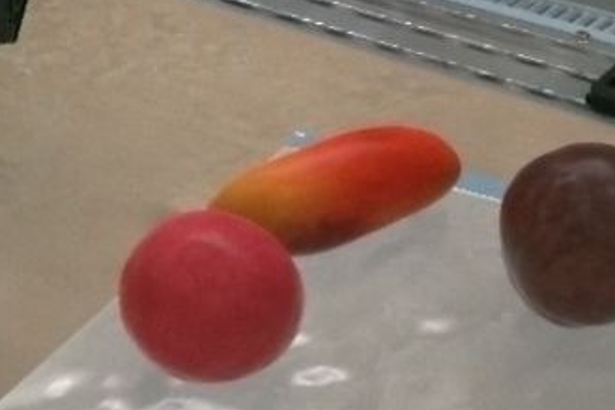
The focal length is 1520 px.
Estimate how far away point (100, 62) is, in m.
0.894
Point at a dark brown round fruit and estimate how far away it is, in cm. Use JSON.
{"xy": [569, 201], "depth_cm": 61.3}
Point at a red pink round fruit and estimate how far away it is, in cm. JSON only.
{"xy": [242, 309], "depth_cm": 58.1}
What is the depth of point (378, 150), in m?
0.691
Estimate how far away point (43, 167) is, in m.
0.789
